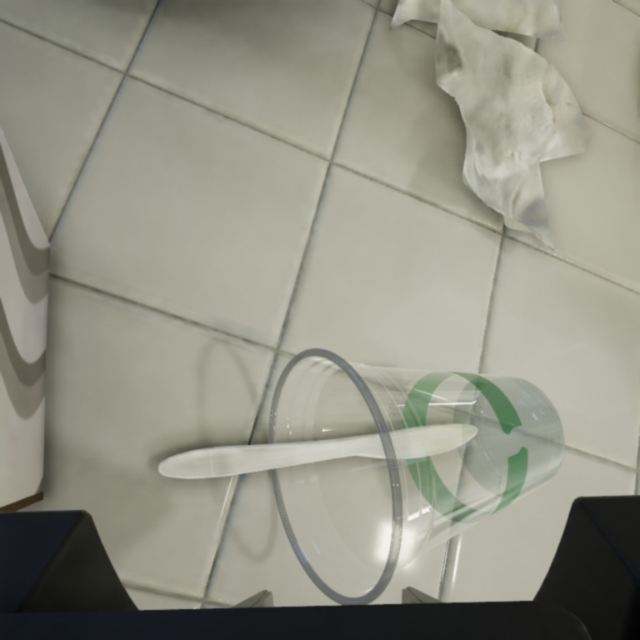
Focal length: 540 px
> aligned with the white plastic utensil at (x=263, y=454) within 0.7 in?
no
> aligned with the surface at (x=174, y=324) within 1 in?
no
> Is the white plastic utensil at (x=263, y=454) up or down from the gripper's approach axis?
Go down.
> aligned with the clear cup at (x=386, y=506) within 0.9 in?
no
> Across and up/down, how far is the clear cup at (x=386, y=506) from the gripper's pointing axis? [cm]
Move 2.5 cm right and 4.7 cm down.
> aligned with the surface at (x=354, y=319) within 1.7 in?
yes
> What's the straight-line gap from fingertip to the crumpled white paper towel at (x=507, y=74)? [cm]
I'd put it at 31.5 cm.
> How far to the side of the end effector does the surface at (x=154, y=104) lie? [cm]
It comes to 8.8 cm left.
